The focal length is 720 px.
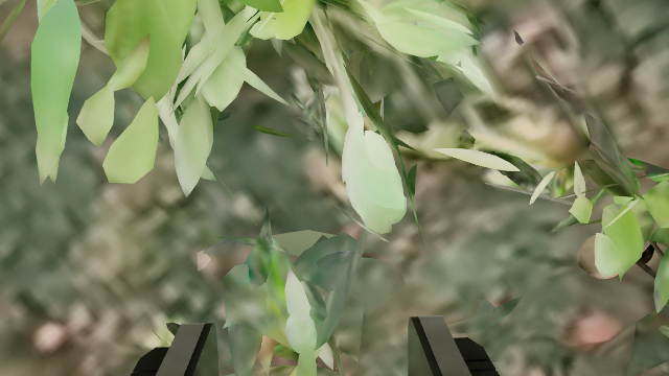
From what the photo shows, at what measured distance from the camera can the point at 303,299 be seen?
159mm

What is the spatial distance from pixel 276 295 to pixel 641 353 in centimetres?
10.4

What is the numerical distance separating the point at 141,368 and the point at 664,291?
0.360ft

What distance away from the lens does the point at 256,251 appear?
0.176 m

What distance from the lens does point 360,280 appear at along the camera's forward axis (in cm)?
18.1

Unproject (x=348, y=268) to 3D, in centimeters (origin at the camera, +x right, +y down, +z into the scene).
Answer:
(0.3, 2.0, 17.6)

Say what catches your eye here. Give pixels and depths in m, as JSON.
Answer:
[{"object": "green grass tuft", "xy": [328, 295], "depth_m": 0.181}]

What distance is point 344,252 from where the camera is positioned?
175 mm

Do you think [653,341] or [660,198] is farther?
[653,341]

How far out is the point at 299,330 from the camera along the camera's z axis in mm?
159

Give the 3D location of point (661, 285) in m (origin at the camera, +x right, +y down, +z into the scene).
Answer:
(0.070, 0.021, 0.155)

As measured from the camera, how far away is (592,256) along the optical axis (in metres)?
0.180

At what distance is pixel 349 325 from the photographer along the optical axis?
0.188 m

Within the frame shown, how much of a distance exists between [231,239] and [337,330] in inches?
1.47

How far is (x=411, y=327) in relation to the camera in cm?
15.1

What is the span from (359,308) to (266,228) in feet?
0.111

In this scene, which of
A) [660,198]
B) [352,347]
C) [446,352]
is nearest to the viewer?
[446,352]

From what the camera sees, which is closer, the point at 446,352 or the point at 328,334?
the point at 446,352
